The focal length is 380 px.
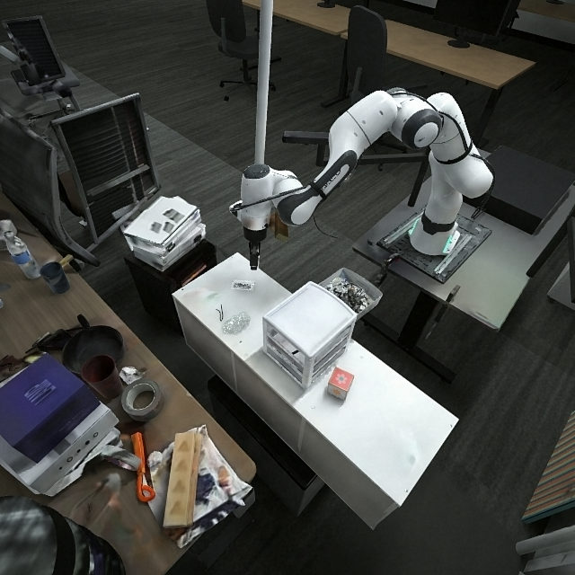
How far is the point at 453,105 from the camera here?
1.046 metres

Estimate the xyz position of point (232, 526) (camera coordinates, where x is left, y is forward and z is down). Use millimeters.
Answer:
(220, 1522, 950)

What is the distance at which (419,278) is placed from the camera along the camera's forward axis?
4.697ft

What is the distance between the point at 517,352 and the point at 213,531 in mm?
1818

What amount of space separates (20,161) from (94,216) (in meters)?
0.566

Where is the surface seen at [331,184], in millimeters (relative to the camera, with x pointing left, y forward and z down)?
(-116, 1019, -274)

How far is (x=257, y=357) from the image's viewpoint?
45.11 inches

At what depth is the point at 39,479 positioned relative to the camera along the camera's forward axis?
0.849 m

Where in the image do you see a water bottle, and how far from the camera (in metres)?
(26, 264), 1.351 metres

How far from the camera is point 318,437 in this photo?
1037 millimetres

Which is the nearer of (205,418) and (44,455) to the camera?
(44,455)

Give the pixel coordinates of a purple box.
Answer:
[48,400]

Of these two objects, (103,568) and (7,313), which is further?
(7,313)

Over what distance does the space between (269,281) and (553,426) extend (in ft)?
5.367

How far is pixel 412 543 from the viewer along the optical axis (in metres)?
1.536

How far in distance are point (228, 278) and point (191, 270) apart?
0.596 metres

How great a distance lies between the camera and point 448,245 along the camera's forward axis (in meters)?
1.507

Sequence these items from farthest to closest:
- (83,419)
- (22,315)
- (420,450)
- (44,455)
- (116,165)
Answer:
(116,165) → (22,315) → (420,450) → (83,419) → (44,455)

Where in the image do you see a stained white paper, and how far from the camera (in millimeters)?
(213, 482), 981 millimeters

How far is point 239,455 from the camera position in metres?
1.033
